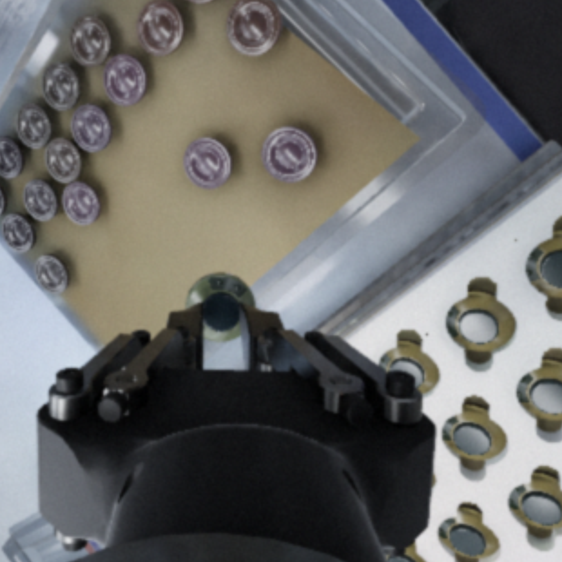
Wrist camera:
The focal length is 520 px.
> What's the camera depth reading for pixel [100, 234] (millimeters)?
371 millimeters
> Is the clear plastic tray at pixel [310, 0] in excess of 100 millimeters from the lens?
Yep
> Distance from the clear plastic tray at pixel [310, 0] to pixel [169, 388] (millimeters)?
234 millimeters
